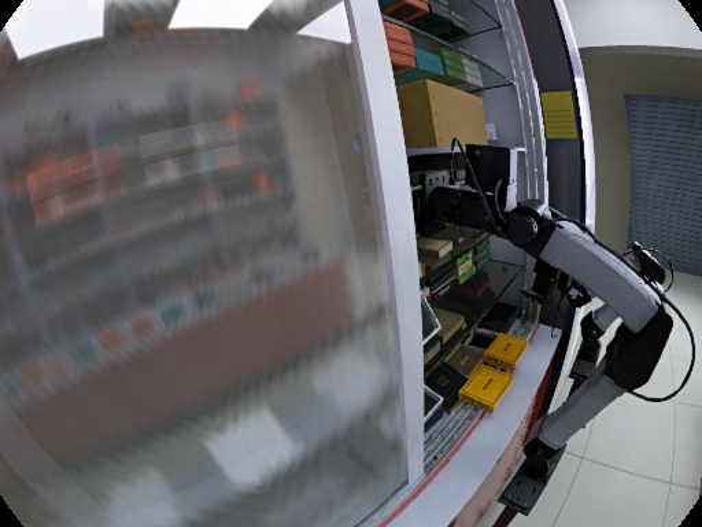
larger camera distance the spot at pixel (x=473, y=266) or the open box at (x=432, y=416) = spot at pixel (x=473, y=266)
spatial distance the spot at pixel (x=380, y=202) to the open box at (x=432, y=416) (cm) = 59.0
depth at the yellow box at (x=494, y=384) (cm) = 64.2
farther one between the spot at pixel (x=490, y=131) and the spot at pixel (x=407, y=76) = spot at pixel (x=490, y=131)
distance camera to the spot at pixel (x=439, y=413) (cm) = 63.3
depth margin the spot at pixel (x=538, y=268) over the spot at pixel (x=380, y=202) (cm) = 37.8
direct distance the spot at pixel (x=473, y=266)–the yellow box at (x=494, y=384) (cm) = 40.9
